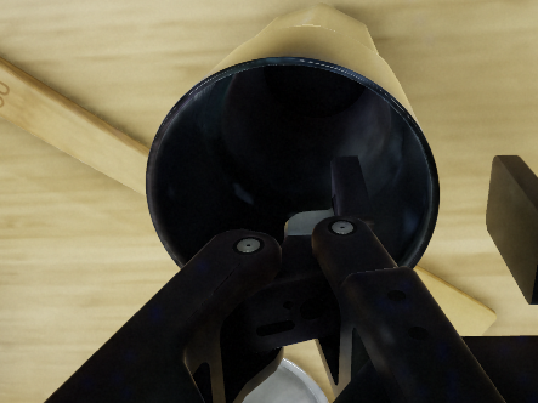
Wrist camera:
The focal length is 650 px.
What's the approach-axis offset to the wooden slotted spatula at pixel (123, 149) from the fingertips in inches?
4.8 in
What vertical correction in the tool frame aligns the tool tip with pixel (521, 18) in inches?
0.8 in up
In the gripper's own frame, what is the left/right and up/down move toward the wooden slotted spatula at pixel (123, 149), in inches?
4.5 in to the left; 1.6 in down
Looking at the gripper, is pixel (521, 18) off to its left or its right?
right
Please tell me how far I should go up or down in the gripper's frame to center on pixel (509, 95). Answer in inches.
0.5 in down
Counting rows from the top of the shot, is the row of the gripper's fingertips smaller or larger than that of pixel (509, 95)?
larger
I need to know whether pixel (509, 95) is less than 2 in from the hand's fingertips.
no
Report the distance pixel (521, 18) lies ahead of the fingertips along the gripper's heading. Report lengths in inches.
4.6 in
